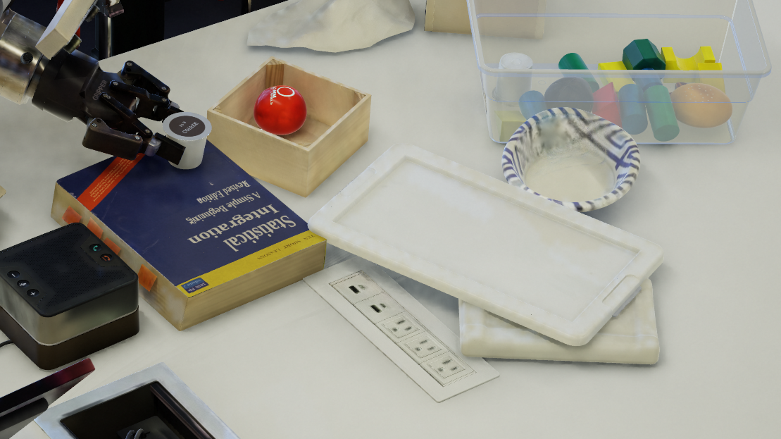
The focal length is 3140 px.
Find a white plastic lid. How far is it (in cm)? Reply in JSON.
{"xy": [440, 211], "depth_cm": 335.4}
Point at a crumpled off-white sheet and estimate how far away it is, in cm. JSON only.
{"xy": [348, 17], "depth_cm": 364.6}
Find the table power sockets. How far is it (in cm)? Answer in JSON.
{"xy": [360, 292], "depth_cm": 329.2}
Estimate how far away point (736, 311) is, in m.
3.302
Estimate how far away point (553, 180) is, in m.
3.454
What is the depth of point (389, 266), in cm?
326.9
